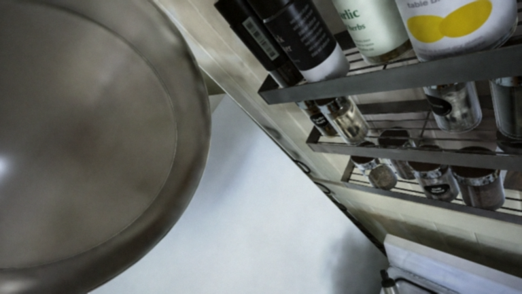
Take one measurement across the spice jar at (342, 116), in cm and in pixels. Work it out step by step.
Physical span ≈ 3.9 cm
Endpoints: (332, 125), (356, 106)
Span in pixels = √((356 - 332)² + (125 - 106)²) = 31 px
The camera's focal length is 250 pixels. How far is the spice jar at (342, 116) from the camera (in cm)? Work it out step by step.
Depth = focal length · physical span / span in pixels = 250 · 3.9 / 31 = 31.5 cm
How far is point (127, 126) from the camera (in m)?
0.17
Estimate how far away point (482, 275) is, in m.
0.57
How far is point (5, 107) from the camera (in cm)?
12.5
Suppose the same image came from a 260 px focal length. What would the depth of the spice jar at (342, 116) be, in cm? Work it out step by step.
Depth = focal length · physical span / span in pixels = 260 · 3.9 / 31 = 32.7 cm
